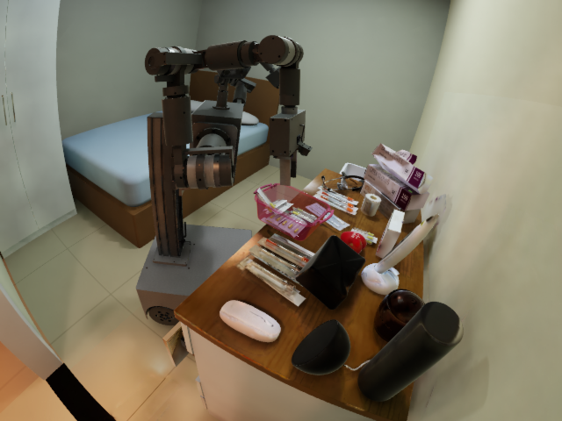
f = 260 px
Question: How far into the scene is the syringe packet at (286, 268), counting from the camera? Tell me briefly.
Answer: It's 0.550 m away.

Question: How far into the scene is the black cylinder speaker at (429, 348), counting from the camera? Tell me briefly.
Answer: It's 0.248 m away.

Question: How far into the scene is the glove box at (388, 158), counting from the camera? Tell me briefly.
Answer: It's 0.854 m away.

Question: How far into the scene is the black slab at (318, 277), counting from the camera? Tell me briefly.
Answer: It's 0.466 m away.

